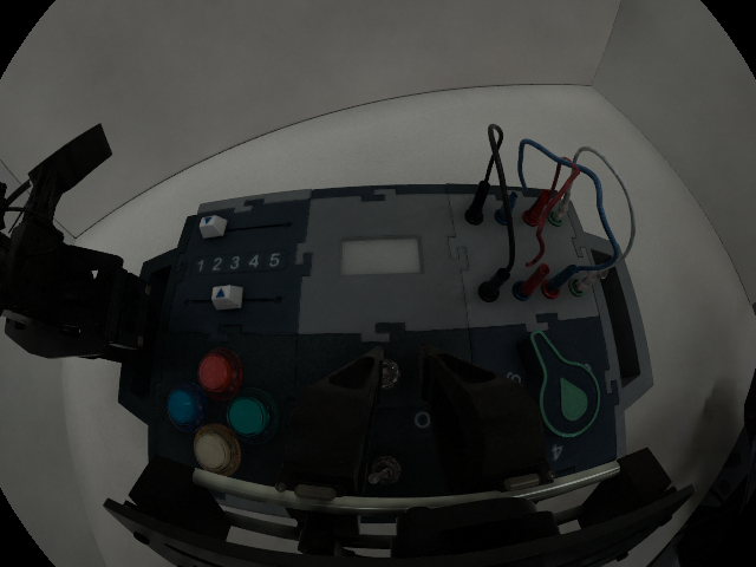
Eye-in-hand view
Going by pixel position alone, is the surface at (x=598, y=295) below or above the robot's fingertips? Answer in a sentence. The surface at (x=598, y=295) appears above the robot's fingertips in the frame.
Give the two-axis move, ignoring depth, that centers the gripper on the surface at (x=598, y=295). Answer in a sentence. Pointing the fingers straight at the surface at (x=598, y=295) calls for a shift of 5.6 inches right and 0.8 inches up.
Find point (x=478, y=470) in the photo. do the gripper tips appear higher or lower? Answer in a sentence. In the photo, the gripper tips appear higher than point (x=478, y=470).
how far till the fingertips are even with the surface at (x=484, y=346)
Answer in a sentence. Measured along the approach axis, the fingertips are short of the surface at (x=484, y=346) by 0.8 inches.
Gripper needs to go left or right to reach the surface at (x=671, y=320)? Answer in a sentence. In this image, the surface at (x=671, y=320) sits on the gripper's right.
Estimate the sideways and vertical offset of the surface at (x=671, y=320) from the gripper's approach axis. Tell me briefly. Move the gripper 14.1 inches right and 1.6 inches down.
